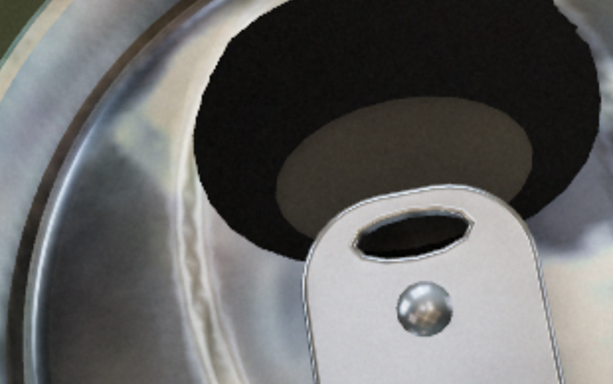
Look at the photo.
The estimated depth of point x=467, y=155 from the camera is 8.7 cm.
A straight line from point x=434, y=30 to point x=311, y=291 would be 1.6 cm long.
In this image, the depth of point x=208, y=88 is roughly 9.1 cm.
From the viewpoint of this photo, point x=204, y=331 is 8.7 cm away.
